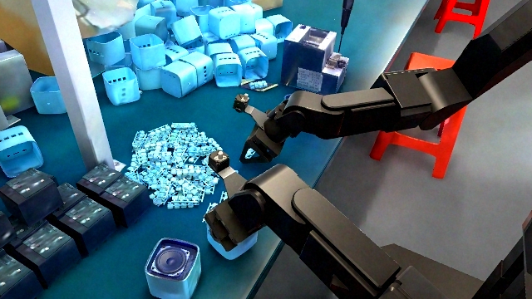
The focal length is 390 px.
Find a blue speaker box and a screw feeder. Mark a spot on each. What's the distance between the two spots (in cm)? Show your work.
Blue speaker box: pixel (164, 266), depth ≈ 61.8 cm
Screw feeder: pixel (305, 58), depth ≈ 108.8 cm
Gap in the image plane ≈ 51.4 cm
Depth gap = 108.8 - 61.8 = 47.0 cm
Total distance = sqrt(gap in the image plane^2 + depth gap^2) = sqrt(51.4^2 + 47.0^2) = 69.6 cm
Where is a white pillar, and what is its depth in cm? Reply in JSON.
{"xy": [83, 120], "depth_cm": 71.1}
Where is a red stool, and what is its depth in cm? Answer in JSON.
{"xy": [445, 152], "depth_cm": 184.9}
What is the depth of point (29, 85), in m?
0.976
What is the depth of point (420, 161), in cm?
202.6
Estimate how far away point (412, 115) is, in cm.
77.3
